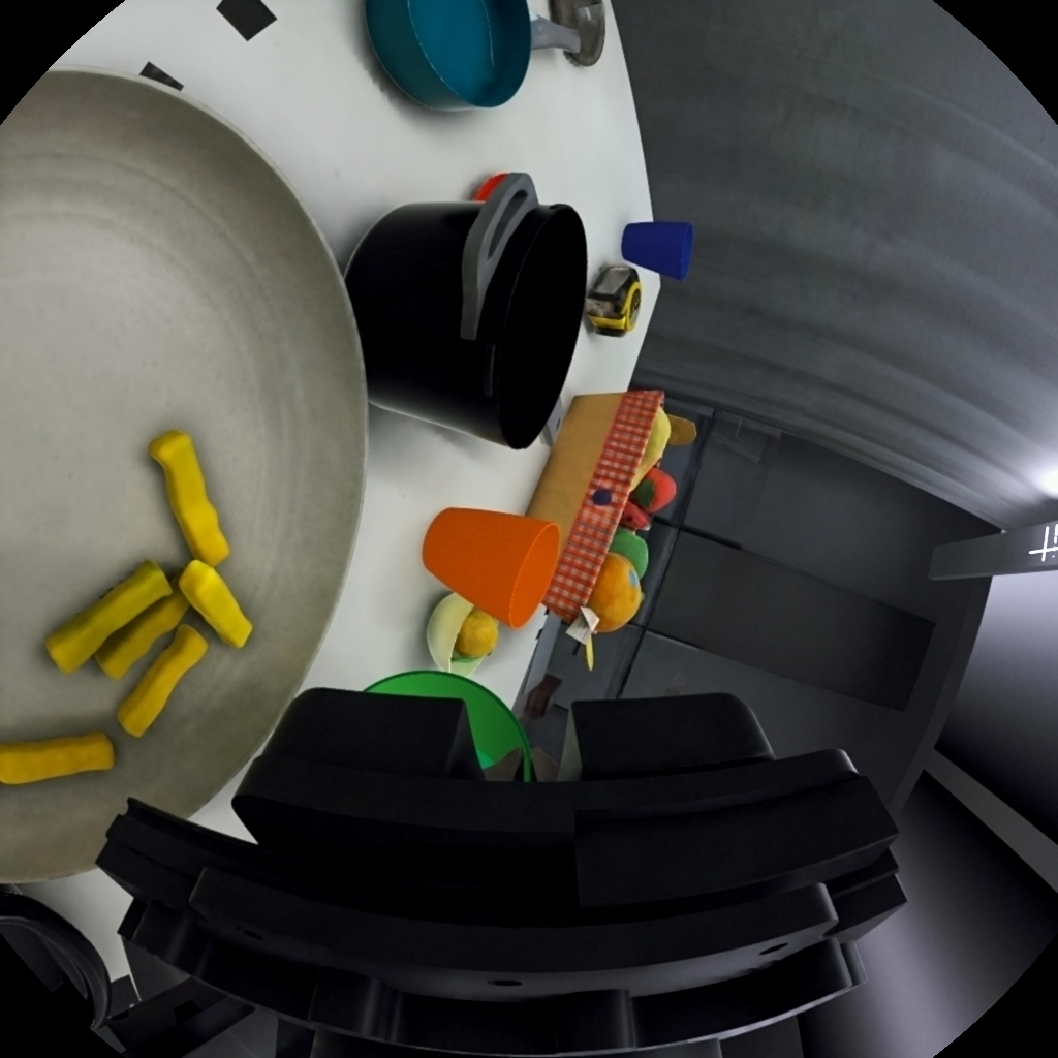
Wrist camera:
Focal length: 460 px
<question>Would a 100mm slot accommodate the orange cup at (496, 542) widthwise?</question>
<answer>Yes</answer>
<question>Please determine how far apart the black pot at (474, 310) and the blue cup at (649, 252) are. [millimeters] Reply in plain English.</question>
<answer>I get 446mm.</answer>
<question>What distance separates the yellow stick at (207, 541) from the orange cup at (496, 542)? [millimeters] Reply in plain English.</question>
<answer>Best guess: 178mm.</answer>
